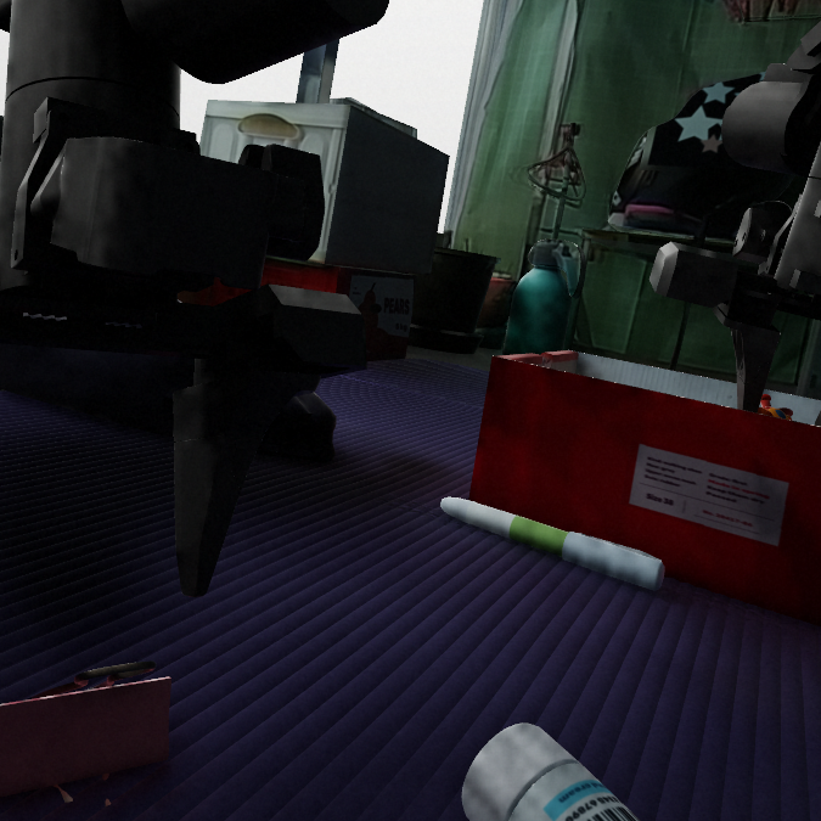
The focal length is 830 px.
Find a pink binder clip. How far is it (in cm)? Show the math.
Position in the image: (35, 746)
Opposite edges: (61, 686), (90, 776)
Span in pixels = sqrt((90 - 61)**2 + (776 - 686)**2) = 95 px
Physical span ~ 2.7 cm
Depth = focal length * physical span / span in pixels = 830 * 2.7 / 95 = 23.6 cm
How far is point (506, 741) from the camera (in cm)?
22.1
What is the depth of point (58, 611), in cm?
32.1
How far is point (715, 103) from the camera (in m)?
1.81
